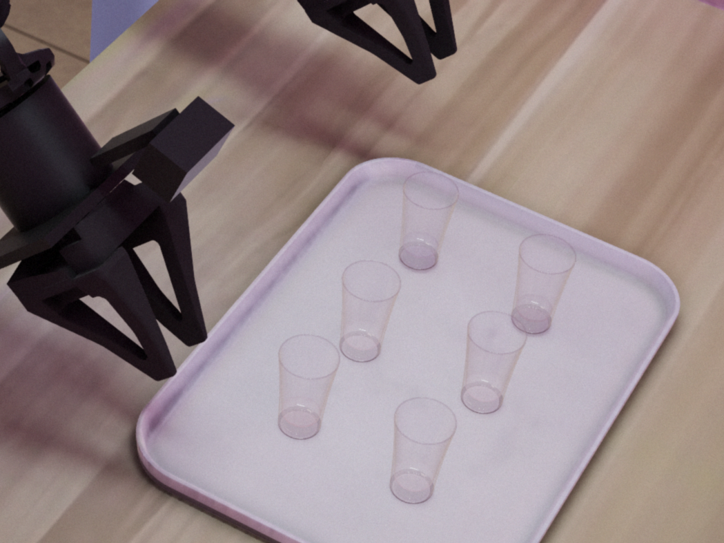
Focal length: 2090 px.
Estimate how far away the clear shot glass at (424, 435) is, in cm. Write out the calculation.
Real size: about 5.9 cm
Endpoints: (420, 502), (427, 397)
Apparent size = sqrt((427 - 420)^2 + (502 - 397)^2) = 105 px
Depth = focal length * real size / apparent size = 2090 * 5.9 / 105 = 117.4 cm
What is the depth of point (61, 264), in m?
1.009
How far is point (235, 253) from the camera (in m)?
1.251
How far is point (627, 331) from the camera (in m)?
1.237
